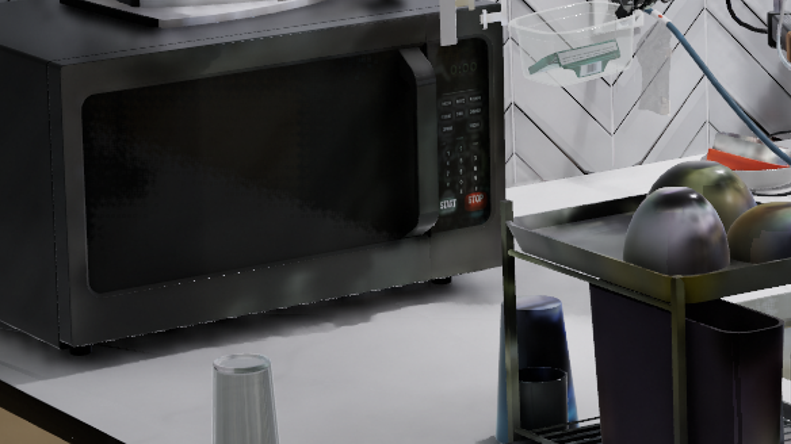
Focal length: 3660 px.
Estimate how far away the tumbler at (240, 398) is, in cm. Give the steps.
True span ≈ 5.8 cm
Edges: (212, 398), (274, 398)
Span in the image = 274 - 212 = 62 px
Distance = focal length * true span / span in the image = 3660 * 5.8 / 62 = 342.4 cm
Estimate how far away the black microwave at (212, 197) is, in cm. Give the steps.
True span ≈ 31.8 cm
Edges: (205, 24), (217, 320)
Span in the image = sqrt((217 - 205)^2 + (320 - 24)^2) = 296 px
Distance = focal length * true span / span in the image = 3660 * 31.8 / 296 = 393.2 cm
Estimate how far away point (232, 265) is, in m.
3.92
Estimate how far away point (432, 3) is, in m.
4.07
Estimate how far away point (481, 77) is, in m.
4.06
